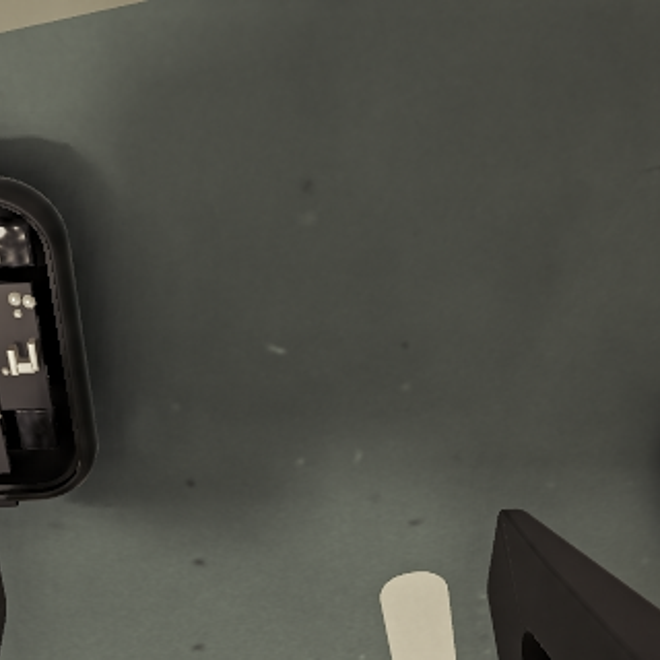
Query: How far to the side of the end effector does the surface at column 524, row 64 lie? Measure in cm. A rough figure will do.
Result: Right 3 centimetres.
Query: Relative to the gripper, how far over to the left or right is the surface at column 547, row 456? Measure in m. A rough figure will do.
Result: Right 0.04 metres.
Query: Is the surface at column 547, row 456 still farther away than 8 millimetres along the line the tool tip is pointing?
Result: Yes.
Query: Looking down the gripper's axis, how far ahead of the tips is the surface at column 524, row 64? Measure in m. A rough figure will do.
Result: Around 0.02 metres.
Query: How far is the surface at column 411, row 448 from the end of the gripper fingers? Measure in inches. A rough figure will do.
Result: Around 1 inch.
